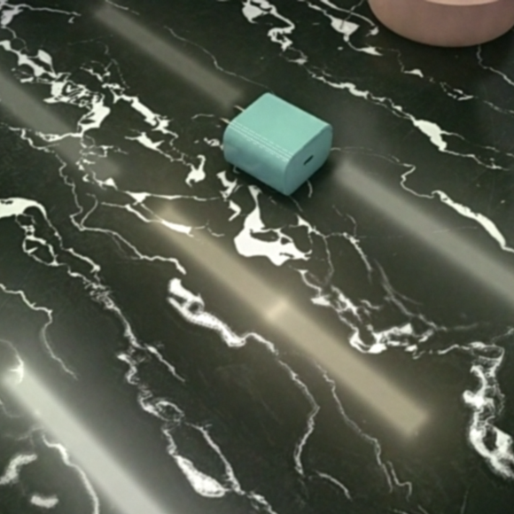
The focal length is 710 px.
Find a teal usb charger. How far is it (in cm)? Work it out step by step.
Pixel: (260, 141)
Edge pixels: (235, 117), (319, 167)
Apparent size = sqrt((319 - 235)^2 + (167 - 117)^2) = 98 px
Physical size ≈ 5.3 cm
Distance from the camera = focal length * physical size / apparent size = 710 * 5.3 / 98 = 38.4 cm
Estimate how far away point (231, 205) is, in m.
0.381
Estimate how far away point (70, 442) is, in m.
0.309
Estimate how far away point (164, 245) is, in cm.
36.7
